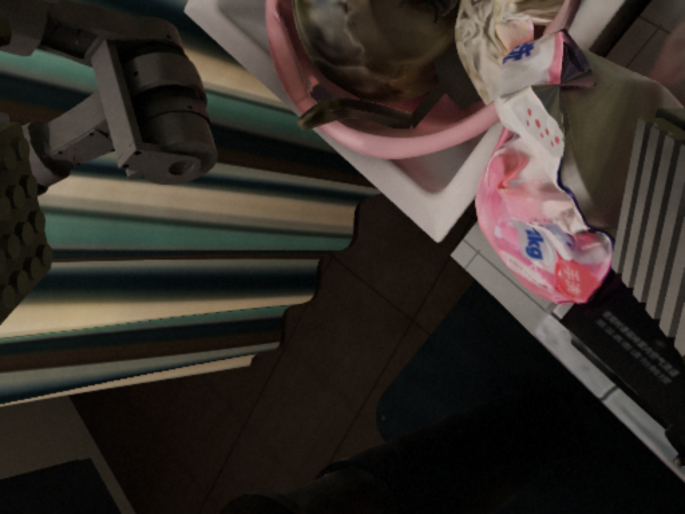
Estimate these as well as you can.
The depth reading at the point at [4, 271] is 0.084 meters.
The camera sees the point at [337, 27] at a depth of 0.757 meters.
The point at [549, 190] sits 0.582 meters from the camera.
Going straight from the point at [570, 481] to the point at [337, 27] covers 0.895 meters.
